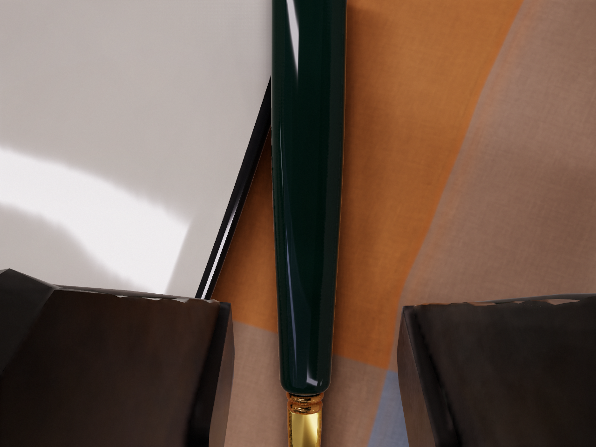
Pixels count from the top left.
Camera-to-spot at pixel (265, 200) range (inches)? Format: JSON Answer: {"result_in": 5.9}
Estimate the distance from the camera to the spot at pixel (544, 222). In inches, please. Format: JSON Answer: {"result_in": 5.9}
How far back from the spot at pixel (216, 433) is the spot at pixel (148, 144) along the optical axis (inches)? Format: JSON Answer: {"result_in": 2.2}
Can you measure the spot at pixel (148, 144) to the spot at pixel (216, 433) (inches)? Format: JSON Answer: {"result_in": 2.9}
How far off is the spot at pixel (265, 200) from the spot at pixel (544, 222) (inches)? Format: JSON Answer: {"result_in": 2.5}
